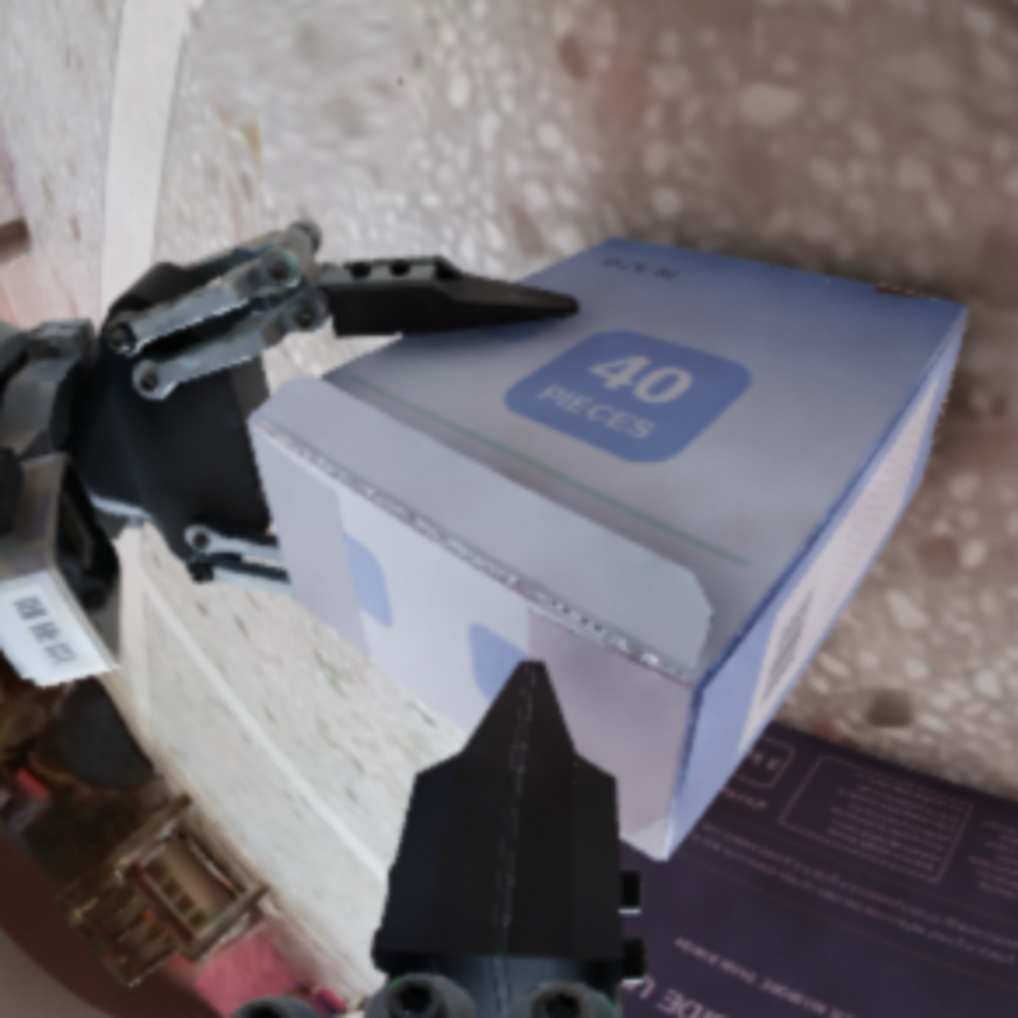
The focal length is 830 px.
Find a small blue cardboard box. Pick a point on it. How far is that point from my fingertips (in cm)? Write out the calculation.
Where the fingertips would meet: at (534, 662), depth ≈ 12.7 cm
Small blue cardboard box: at (666, 474), depth ≈ 15.0 cm
Forward = object depth - fingertip depth = 15.0 - 12.7 = 2.3 cm
Right of the fingertips ≈ 2.3 cm
Down from the fingertips ≈ -2.8 cm
Distance = sqrt(forward^2 + right^2 + down^2) = sqrt(2.3^2 + 2.3^2 + (-2.8)^2) = 4.3 cm
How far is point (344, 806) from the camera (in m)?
0.789
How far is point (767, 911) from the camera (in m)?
0.233
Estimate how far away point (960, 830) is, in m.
0.245
